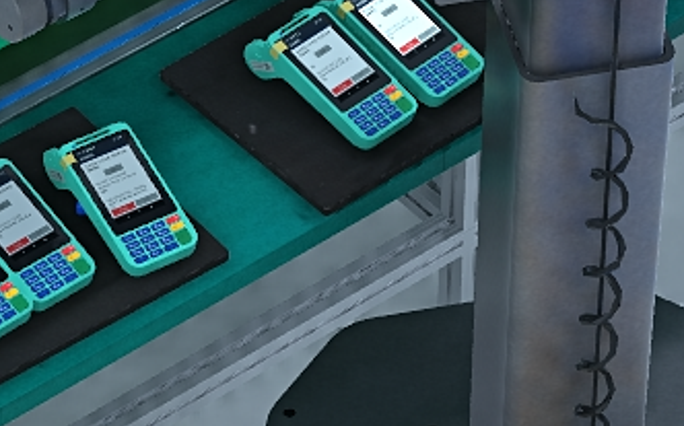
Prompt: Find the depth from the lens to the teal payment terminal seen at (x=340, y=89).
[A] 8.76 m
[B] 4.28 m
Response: [B]

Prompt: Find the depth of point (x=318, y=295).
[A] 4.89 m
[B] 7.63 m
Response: [A]

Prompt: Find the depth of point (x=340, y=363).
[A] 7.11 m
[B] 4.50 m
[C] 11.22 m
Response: [B]

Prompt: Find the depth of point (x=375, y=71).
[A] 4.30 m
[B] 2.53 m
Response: [A]

